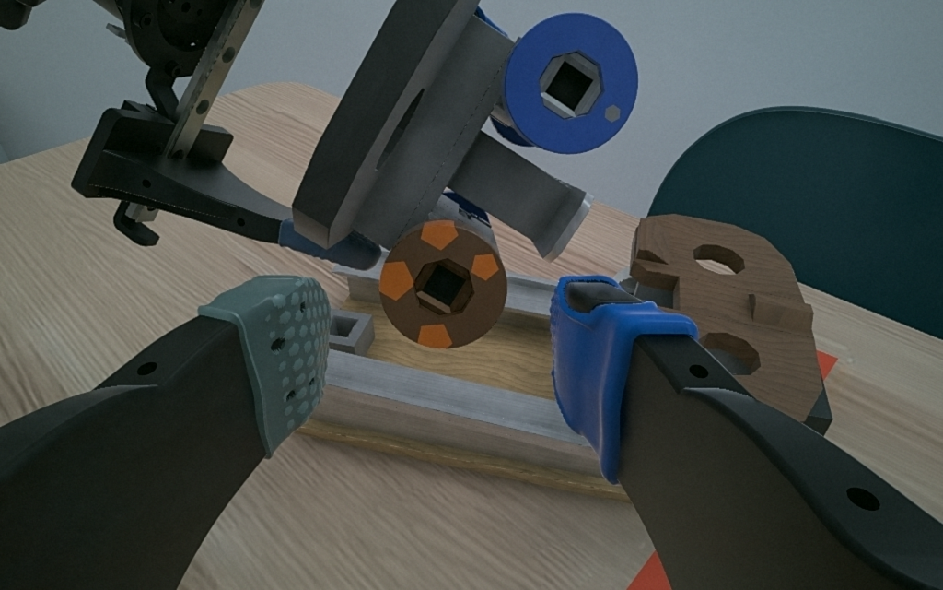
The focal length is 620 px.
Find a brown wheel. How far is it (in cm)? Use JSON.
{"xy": [455, 273], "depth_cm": 16.1}
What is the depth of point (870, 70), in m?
1.12
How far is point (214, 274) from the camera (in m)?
0.44
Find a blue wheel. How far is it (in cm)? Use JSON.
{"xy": [568, 76], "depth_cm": 15.5}
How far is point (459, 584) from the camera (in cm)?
26.6
